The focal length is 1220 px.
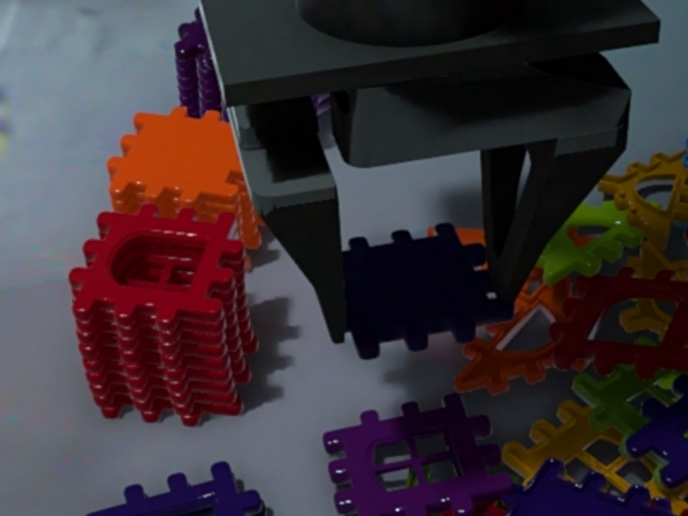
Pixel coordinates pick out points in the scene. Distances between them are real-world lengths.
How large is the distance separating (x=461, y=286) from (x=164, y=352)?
100 mm

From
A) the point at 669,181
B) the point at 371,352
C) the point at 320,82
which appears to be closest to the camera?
the point at 320,82

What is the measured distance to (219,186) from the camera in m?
0.448

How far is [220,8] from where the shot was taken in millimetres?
302

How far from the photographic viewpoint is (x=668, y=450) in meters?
0.380

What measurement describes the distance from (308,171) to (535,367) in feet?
0.537

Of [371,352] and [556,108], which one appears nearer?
[556,108]

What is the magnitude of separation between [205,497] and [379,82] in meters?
0.164

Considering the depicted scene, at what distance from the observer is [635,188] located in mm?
484

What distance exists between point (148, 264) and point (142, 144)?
62 mm

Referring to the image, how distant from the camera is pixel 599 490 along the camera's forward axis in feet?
1.191

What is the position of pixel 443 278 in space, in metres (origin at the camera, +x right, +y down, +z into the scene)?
(0.030, 0.006, 0.370)

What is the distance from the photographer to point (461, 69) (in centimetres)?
27.9

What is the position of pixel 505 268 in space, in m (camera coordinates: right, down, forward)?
(0.046, 0.003, 0.350)

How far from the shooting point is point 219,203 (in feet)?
1.470

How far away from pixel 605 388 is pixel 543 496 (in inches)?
2.17

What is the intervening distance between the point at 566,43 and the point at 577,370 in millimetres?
172

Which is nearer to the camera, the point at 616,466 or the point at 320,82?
the point at 320,82

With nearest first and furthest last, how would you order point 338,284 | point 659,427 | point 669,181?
point 338,284 → point 659,427 → point 669,181

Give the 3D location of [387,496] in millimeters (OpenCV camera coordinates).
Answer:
(13, 73, 376)

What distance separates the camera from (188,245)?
16.37 inches

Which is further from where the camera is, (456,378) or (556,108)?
(456,378)

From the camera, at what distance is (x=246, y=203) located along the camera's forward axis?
0.464m
